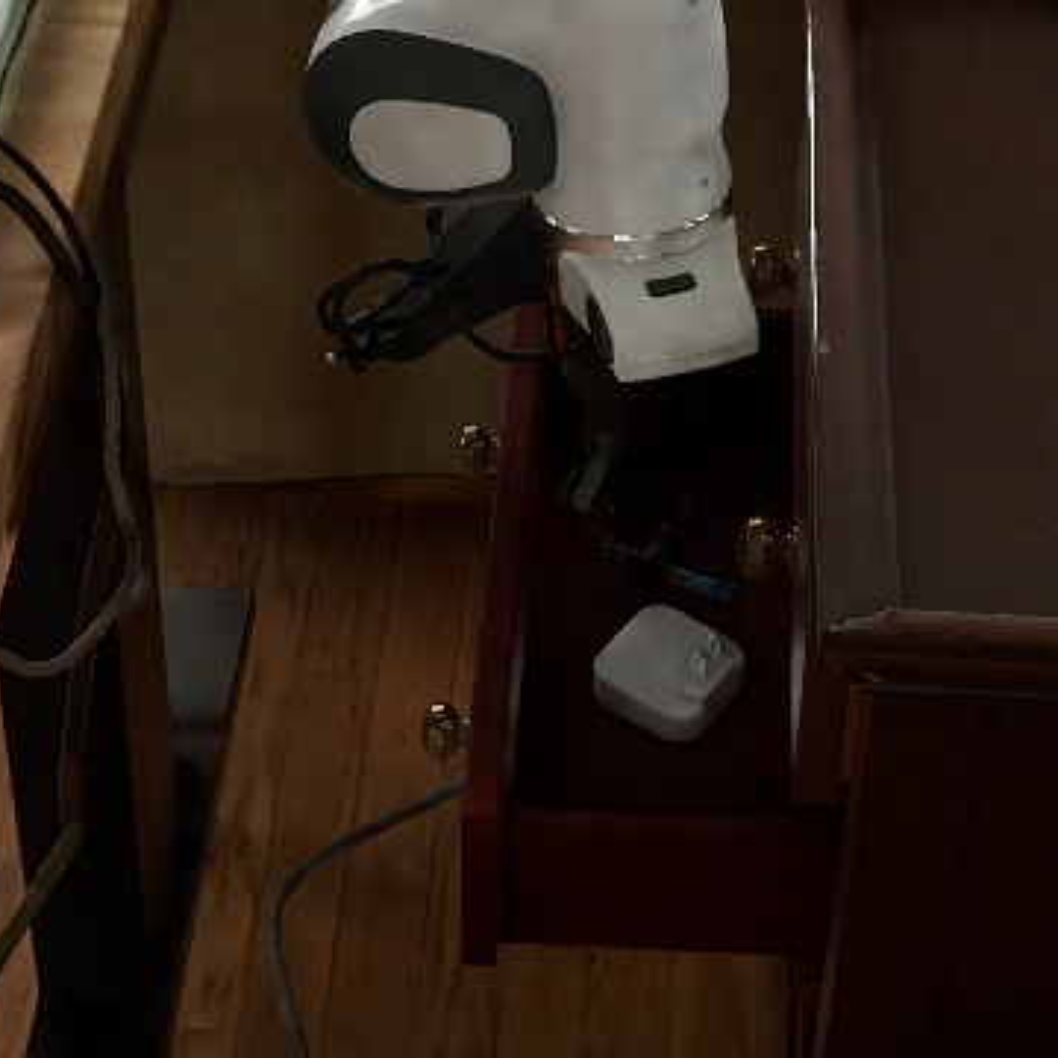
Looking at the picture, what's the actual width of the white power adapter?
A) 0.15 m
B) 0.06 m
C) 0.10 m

B

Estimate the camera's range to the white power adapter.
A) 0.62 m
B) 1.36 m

B

